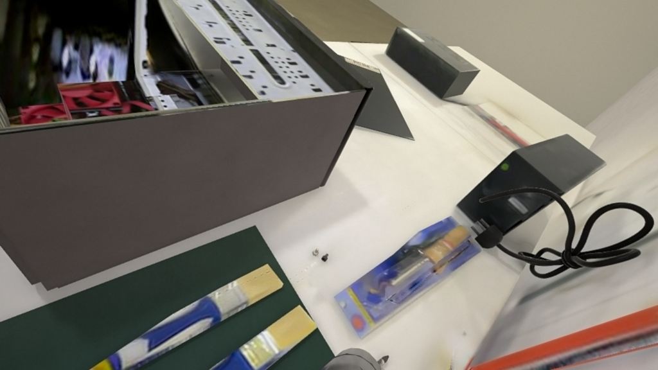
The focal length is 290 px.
Query: From this vantage point, how far off is the black power cord located at (570, 218)?
Result: Approx. 390 millimetres
Query: Which sits further from the lens, the blue handled paint brush located at (215, 304) or the packaged soldering iron located at (436, 259)?
Result: The packaged soldering iron
Query: Kindly provide the distance between the blue handled paint brush located at (215, 304) and the packaged soldering iron located at (436, 259).
Result: Approx. 293 millimetres
